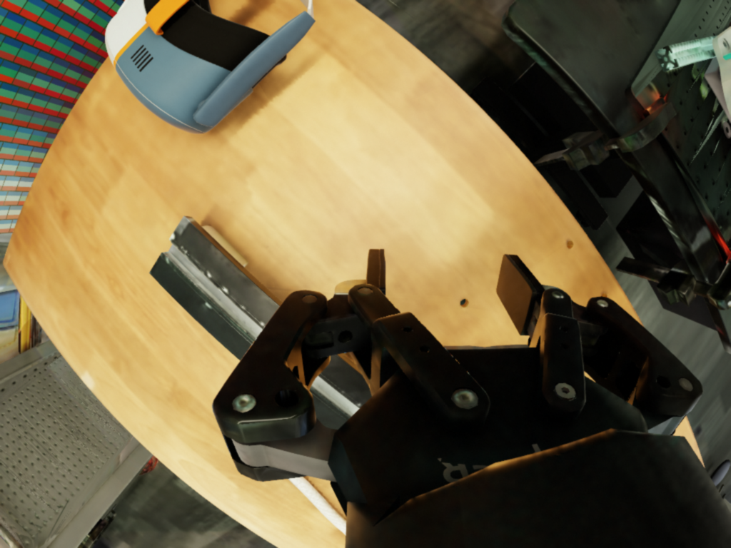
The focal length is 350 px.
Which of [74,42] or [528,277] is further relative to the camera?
[74,42]

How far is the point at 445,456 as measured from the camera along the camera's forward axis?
0.064 meters

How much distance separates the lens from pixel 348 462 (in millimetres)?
64

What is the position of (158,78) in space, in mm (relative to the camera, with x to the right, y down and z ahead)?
(-168, -158, 220)

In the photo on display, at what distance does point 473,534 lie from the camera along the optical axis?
0.107ft

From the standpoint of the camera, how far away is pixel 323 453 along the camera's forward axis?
0.071 metres

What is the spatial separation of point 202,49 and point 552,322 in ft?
0.969

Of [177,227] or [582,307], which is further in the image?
[177,227]

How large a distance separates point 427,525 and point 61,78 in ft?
2.826

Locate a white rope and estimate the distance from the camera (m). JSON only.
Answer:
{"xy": [319, 501], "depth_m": 0.378}

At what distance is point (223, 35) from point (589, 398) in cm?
31.4

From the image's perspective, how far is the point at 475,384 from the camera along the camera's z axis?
7.4 centimetres

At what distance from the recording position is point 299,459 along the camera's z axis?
72mm

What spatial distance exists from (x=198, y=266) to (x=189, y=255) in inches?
0.53

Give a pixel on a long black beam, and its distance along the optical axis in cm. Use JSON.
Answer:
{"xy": [188, 262], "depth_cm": 29.5}

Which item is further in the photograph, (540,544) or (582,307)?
(582,307)

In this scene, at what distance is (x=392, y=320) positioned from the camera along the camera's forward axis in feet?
0.317

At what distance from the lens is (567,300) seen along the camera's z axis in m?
0.115

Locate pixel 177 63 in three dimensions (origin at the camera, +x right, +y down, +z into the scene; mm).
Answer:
(-150, -168, 219)
